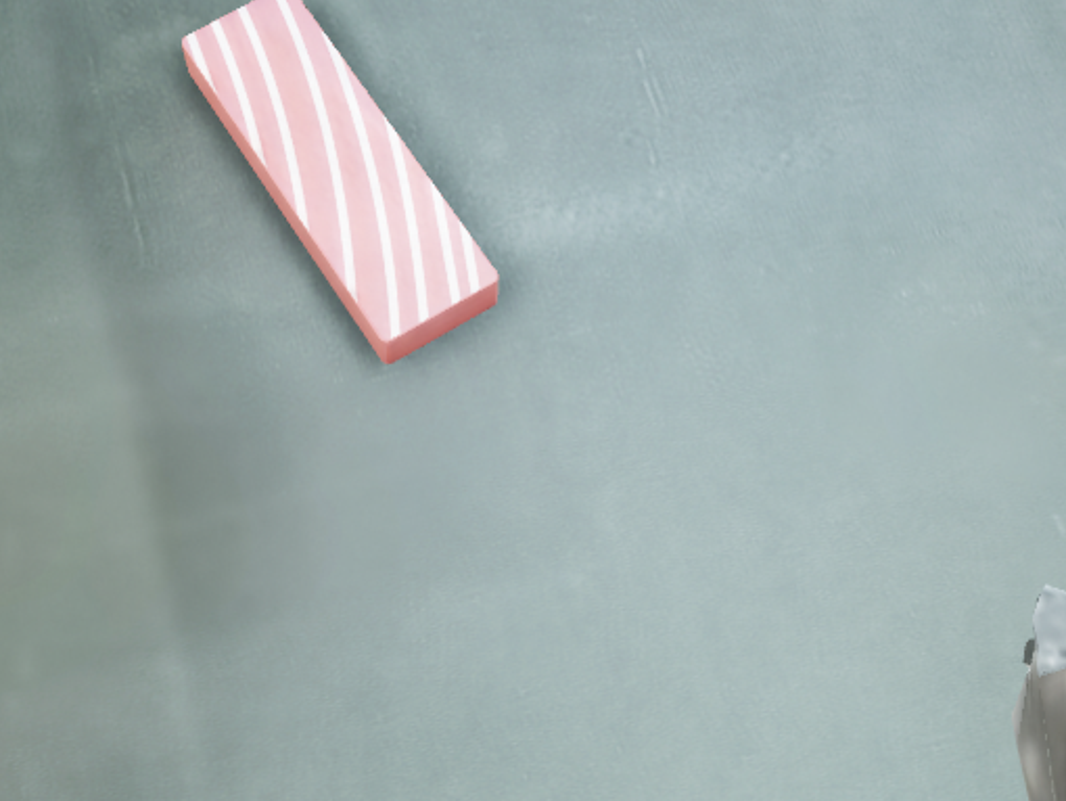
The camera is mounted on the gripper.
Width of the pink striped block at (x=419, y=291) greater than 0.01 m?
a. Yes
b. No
a
